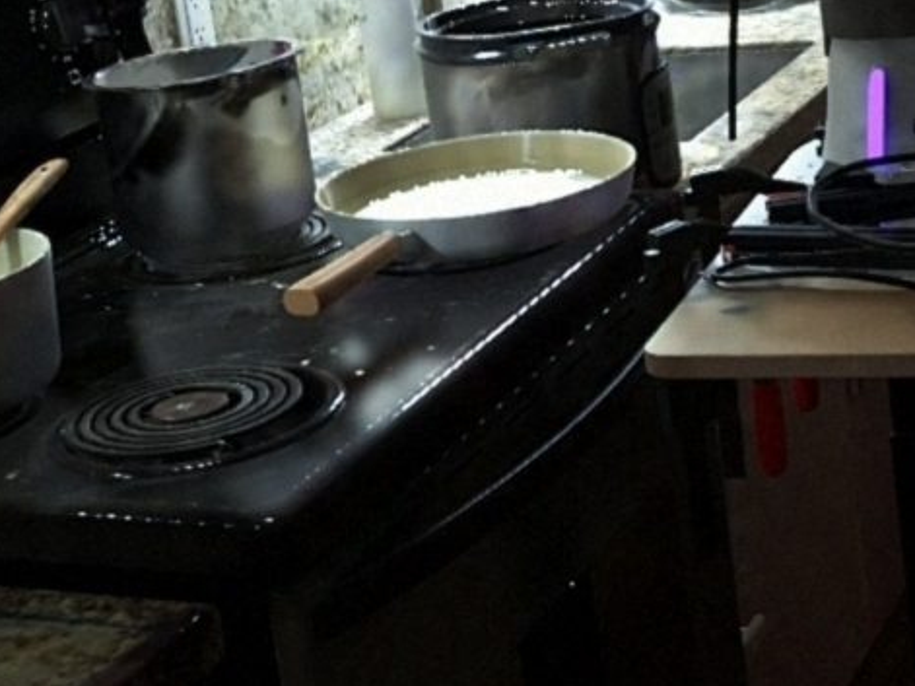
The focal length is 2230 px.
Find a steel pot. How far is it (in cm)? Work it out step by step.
Location: (216, 137)
Endpoints: (107, 168), (308, 134)
Size in pixels = √((308 − 107)² + (168 − 134)²) = 204 px
Actual size ≈ 18.8 cm
Depth = focal length × actual size ÷ size in pixels = 2230 × 18.8 ÷ 204 = 205.5 cm
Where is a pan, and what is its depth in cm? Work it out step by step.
Location: (577, 173)
Endpoints: (334, 238), (634, 150)
Size in pixels = √((634 − 334)² + (238 − 150)²) = 313 px
Actual size ≈ 29.0 cm
Depth = focal length × actual size ÷ size in pixels = 2230 × 29.0 ÷ 313 = 206.6 cm
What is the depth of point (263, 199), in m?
2.02
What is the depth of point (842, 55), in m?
1.75
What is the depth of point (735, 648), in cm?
213.9
